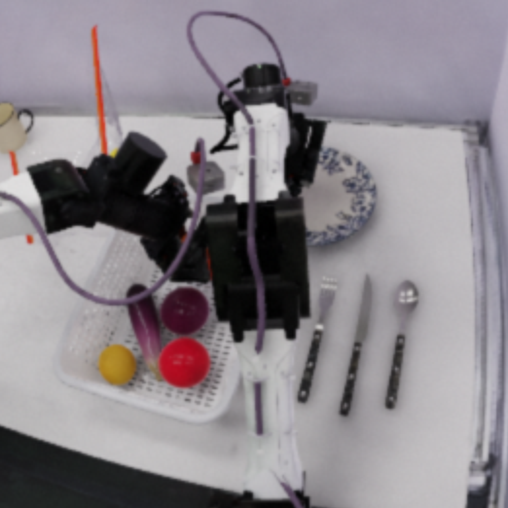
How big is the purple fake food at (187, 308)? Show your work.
Real size ~ 7.4 cm
Edge pixels: (167, 328), (202, 294)
Size in the image = sqrt((202 - 167)**2 + (328 - 294)**2) = 49 px
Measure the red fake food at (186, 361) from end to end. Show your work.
Real size ~ 7.3 cm
Edge pixels: (161, 374), (208, 351)
Size in the image = sqrt((208 - 161)**2 + (374 - 351)**2) = 52 px
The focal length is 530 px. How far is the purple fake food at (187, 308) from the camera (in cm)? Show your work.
Depth = focal length * real size / size in the image = 530 * 7.4 / 49 = 80.0 cm
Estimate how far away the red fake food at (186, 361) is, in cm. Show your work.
Depth = focal length * real size / size in the image = 530 * 7.3 / 52 = 74.4 cm
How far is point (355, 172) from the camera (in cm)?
92.1
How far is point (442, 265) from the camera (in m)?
0.783
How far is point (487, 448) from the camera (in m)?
0.598
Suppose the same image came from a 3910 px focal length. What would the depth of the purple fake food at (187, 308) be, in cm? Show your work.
Depth = focal length * real size / size in the image = 3910 * 7.4 / 49 = 590.5 cm
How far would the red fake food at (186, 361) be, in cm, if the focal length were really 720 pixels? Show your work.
Depth = focal length * real size / size in the image = 720 * 7.3 / 52 = 101.1 cm
